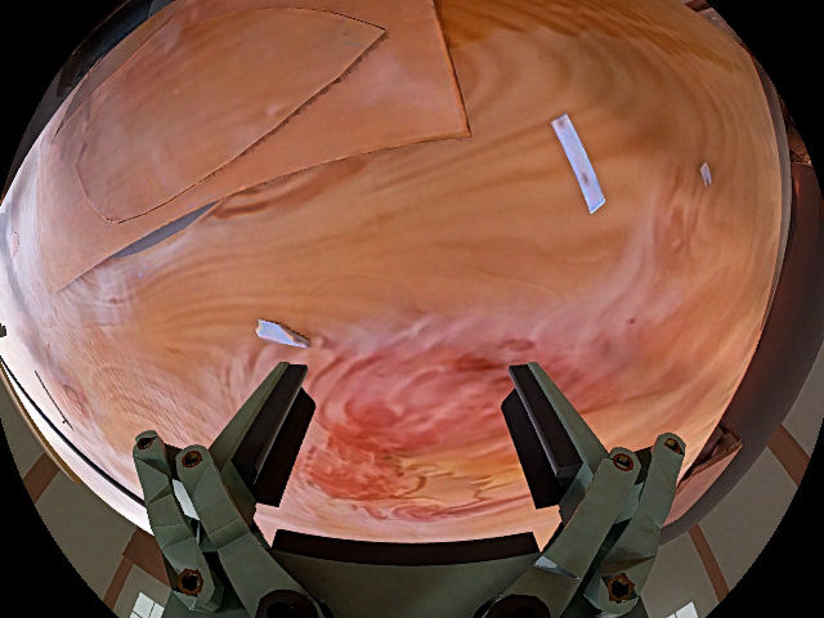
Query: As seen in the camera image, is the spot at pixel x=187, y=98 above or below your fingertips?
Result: above
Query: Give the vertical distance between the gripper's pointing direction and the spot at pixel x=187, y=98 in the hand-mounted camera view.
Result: 152 mm up
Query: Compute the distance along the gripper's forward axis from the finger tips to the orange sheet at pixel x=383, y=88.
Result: approx. 48 mm
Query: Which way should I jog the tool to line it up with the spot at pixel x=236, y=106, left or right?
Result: left
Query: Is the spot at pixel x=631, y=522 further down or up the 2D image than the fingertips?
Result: down
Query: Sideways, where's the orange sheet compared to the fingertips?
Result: 13 mm to the left
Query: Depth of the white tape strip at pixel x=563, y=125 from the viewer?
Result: approx. 120 mm
